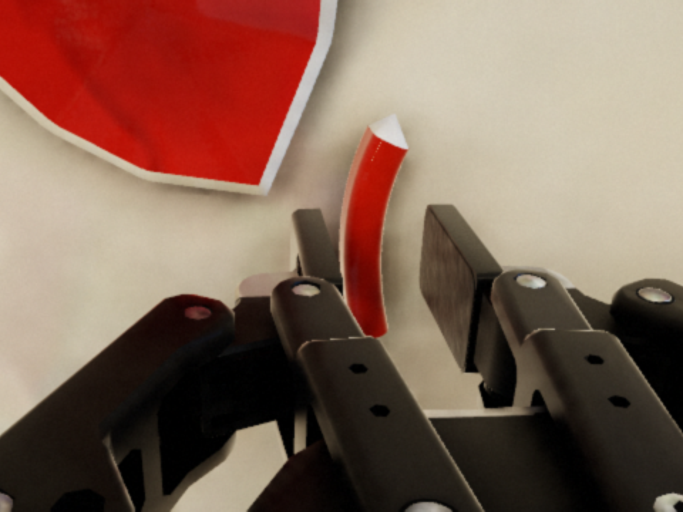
Tell me which way, left or right, the TCP should go for the spot at (121, 160).
Left
If the end effector should aim straight at the spot at (345, 2), what in-plane move is needed?
Left 0.6 cm; up 5.2 cm
How far must you still advance to be level with the spot at (121, 160)?
0.8 cm
Does the TCP fall short of the spot at (345, 2) after 0.71 cm along its heading?
Yes
